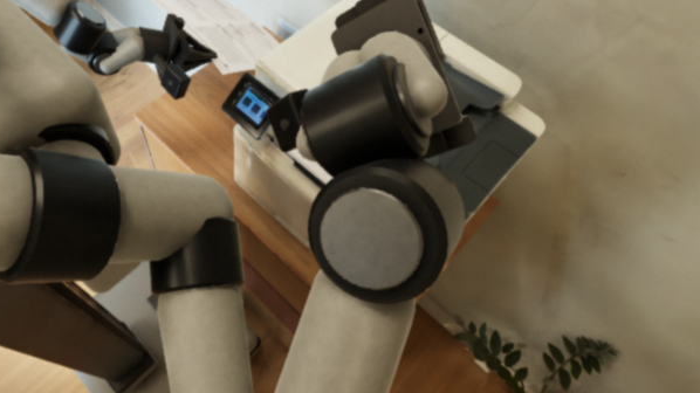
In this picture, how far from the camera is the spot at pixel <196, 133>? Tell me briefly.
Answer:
Somewhere near 98.7 centimeters.
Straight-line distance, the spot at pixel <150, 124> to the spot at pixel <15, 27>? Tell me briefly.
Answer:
~69.6 centimeters
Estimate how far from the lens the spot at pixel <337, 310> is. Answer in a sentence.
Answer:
The spot at pixel <337, 310> sits about 21.9 centimeters away.
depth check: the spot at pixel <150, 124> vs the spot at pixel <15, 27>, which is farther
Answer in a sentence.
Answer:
My answer is the spot at pixel <150, 124>.
